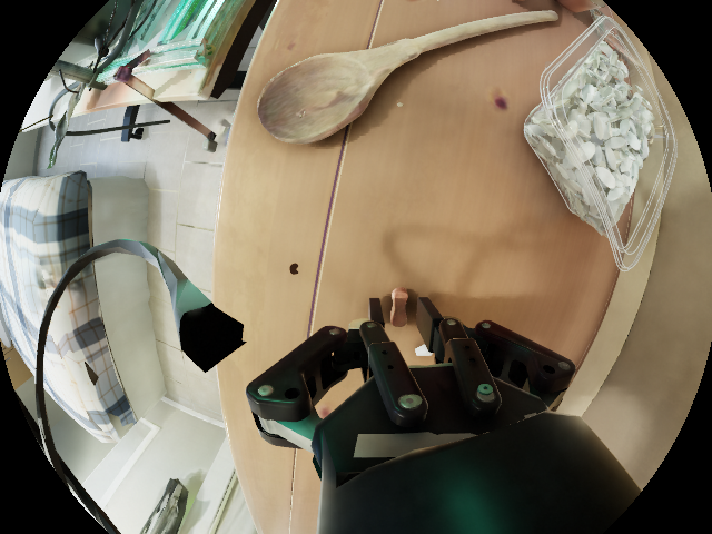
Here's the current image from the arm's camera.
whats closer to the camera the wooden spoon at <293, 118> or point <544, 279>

The closer one is the wooden spoon at <293, 118>.

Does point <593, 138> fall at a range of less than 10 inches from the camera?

Yes.

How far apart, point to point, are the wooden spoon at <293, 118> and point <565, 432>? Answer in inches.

Straight line: 7.1 inches.

